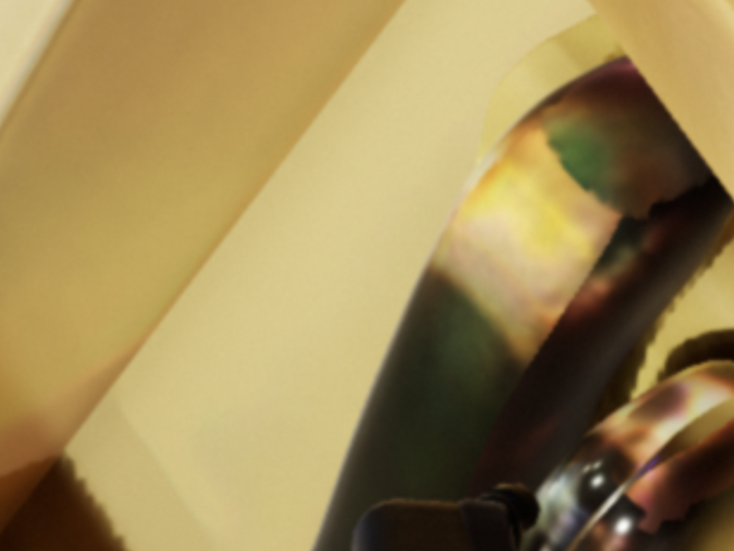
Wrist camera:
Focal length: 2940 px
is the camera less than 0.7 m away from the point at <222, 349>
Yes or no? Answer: Yes.
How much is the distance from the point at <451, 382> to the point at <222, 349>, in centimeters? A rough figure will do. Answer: I get 19 cm.
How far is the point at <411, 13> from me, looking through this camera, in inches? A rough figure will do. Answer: It's about 16 in away.
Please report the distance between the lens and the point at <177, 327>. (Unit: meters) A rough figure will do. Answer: The depth is 0.50 m.
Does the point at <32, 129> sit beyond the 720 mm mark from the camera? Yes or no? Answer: No.
